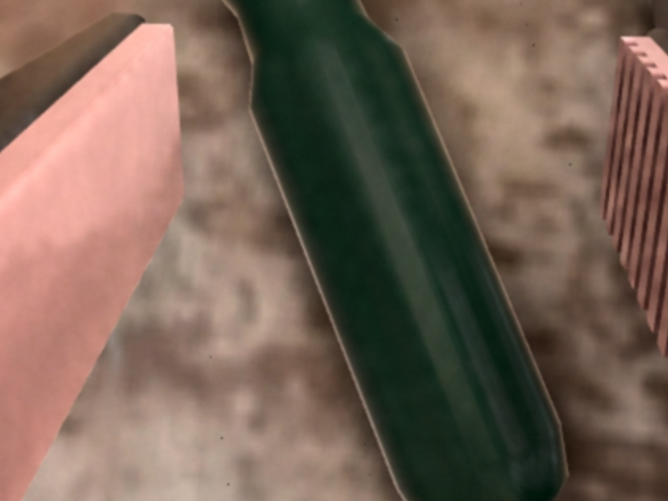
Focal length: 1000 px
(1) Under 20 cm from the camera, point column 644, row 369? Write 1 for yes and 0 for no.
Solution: 1
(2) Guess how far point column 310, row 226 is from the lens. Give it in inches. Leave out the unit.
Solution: 4.6
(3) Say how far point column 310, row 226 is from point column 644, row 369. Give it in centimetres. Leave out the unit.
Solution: 4.9
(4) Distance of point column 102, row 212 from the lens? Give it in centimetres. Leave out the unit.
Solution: 8.1
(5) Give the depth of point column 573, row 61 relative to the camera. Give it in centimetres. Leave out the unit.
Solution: 13.7
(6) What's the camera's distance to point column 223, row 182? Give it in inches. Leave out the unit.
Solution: 5.4
